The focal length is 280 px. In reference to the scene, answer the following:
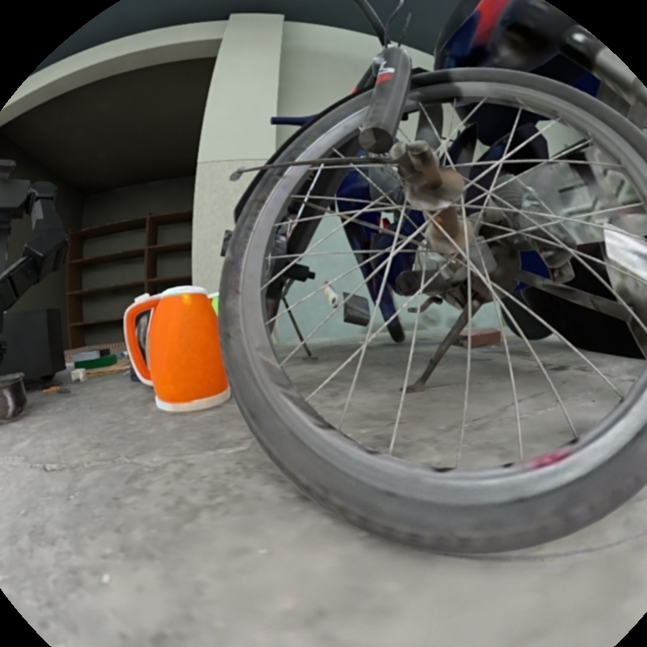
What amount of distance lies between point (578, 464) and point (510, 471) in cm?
4.3

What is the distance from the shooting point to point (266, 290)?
64.5 centimetres

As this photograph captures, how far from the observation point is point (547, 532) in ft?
0.279

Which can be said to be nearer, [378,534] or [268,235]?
[378,534]

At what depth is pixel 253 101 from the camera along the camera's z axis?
1280mm

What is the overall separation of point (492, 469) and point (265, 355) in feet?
0.663

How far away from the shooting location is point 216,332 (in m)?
0.496

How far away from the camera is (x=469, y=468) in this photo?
13.9 centimetres

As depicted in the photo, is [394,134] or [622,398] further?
[394,134]

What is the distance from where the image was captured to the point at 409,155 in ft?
0.511

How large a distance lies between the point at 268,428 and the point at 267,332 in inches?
3.79

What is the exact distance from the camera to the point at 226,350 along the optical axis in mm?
262

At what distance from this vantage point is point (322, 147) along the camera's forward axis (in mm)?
313

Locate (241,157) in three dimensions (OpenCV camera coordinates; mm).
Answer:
(-438, -891, 1289)

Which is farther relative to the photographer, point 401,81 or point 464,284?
point 464,284

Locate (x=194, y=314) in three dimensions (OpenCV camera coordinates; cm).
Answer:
(-22.7, -2.0, 46.3)

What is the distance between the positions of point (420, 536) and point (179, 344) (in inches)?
17.52
